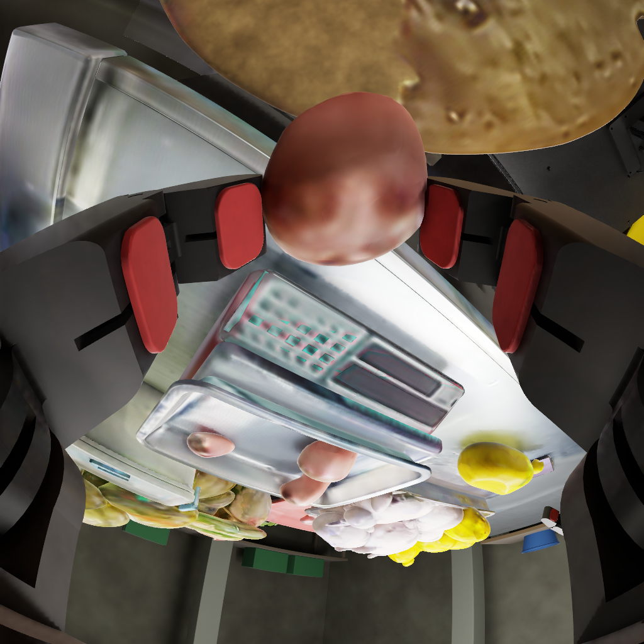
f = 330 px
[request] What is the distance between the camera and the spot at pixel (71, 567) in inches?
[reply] 1.3
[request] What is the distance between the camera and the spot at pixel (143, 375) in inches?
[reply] 2.9
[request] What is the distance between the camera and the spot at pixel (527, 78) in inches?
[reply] 9.1
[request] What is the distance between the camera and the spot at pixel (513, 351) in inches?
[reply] 3.0
